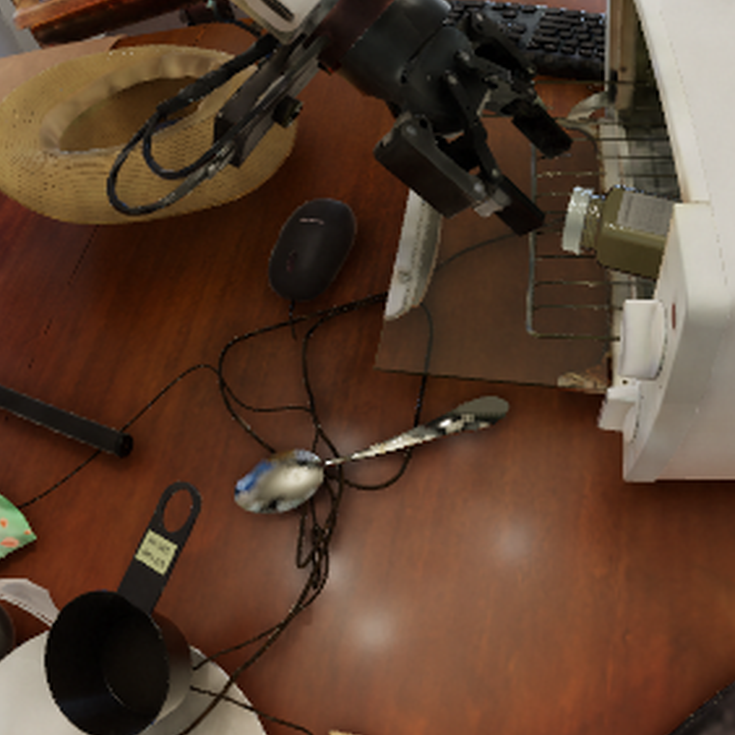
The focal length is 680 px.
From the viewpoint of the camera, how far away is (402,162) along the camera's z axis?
1.121 ft

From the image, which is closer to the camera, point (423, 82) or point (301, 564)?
point (423, 82)

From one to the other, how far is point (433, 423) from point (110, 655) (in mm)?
262

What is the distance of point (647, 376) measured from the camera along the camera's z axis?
31.9cm

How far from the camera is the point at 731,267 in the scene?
261mm

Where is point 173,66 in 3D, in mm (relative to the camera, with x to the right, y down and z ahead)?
(-195, -304, 624)

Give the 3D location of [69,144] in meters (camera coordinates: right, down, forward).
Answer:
(-0.316, -0.232, 0.647)

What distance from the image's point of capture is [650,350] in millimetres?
316

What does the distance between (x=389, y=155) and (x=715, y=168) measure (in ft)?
0.55

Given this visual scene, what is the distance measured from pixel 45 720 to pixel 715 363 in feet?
1.48

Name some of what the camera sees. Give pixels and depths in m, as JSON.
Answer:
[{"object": "black measuring cup", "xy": [126, 684], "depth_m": 0.378}, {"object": "black computer mouse", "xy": [314, 264], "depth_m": 0.537}]

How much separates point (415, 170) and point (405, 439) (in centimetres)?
19.5

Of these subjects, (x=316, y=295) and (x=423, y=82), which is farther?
(x=316, y=295)

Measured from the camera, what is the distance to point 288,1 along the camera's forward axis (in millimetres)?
269

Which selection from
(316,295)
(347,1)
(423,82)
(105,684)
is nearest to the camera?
(347,1)

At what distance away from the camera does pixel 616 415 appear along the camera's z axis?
0.38m

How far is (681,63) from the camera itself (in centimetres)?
33.2

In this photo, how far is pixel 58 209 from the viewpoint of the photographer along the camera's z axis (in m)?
0.53
